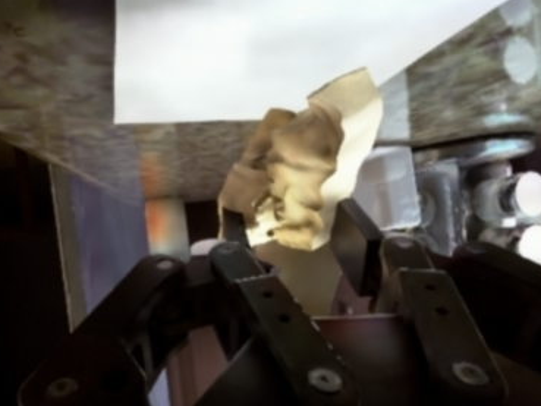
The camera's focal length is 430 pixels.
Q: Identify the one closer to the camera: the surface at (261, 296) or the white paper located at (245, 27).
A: The nearer one is the surface at (261, 296).
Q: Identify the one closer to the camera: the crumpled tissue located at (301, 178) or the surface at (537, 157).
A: The nearer one is the crumpled tissue located at (301, 178).
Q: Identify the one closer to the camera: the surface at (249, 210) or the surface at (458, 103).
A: The nearer one is the surface at (249, 210).
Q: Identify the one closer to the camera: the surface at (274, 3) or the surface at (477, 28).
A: The nearer one is the surface at (274, 3).
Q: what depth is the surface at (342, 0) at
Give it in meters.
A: It's 0.171 meters away.
